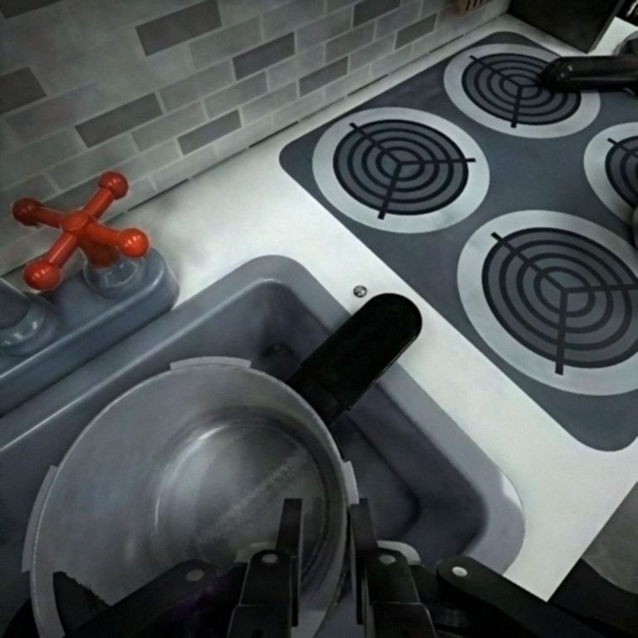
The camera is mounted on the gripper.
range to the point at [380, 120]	27.2 centimeters
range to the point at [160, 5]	16.8 centimeters
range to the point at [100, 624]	7.9 centimeters
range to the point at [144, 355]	18.7 centimeters
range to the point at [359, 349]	17.3 centimeters
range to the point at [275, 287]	21.1 centimeters
